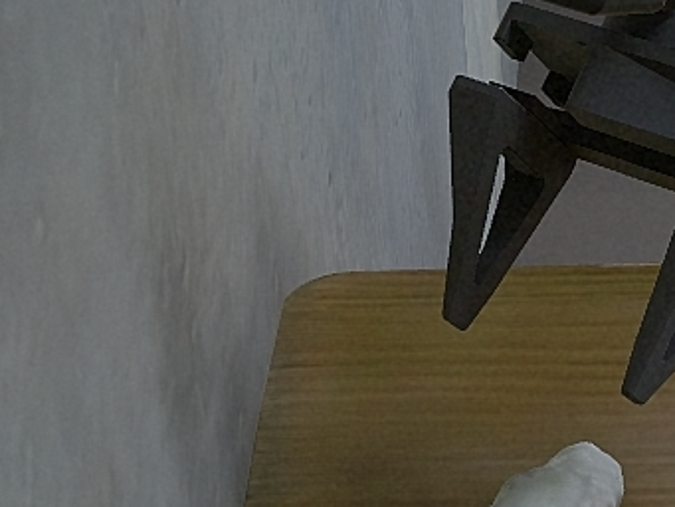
Q: Give me the depth of pixel (319, 357). In cm, please.
A: 73.2
Q: Taking pixel (60, 311) as the closer one, how much farther is pixel (157, 195)? In cm, please.
A: 10.0
Q: depth of pixel (96, 143)
In cm, please.
A: 49.9
Q: How far does the camera sit from pixel (349, 14)? In cm, please.
A: 97.4
Q: depth from camera for pixel (577, 193)
In cm, please.
A: 232.5
Q: Depth estimate for pixel (377, 52), please. In cm, please.
A: 108.2
